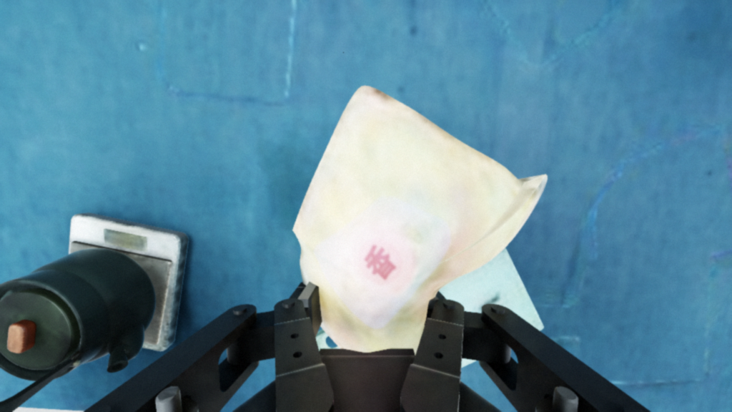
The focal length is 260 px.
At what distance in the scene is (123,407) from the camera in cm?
6.2

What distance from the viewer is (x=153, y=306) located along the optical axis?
0.761 ft

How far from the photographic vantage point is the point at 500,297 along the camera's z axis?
0.592 feet

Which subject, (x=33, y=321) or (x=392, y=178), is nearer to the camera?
(x=392, y=178)

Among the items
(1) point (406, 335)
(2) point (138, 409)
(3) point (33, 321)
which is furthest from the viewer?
(3) point (33, 321)

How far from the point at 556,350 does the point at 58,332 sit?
0.988ft

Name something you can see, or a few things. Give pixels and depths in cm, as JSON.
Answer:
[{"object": "black kettle", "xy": [110, 290], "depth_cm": 20.3}]

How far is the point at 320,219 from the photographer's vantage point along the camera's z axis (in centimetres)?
12.6

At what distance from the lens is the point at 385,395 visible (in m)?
0.066

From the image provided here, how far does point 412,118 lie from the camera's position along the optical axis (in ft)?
0.402

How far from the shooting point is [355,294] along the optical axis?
114 millimetres

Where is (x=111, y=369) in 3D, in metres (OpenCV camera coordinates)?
(-0.192, 0.123, 0.193)

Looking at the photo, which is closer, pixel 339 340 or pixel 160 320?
pixel 339 340

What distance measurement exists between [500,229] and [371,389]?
81 mm

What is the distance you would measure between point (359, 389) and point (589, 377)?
0.208ft

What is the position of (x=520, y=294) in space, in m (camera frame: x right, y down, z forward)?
(0.108, 0.062, 0.180)

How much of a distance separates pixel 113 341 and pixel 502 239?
0.292m

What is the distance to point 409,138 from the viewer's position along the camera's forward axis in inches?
4.60
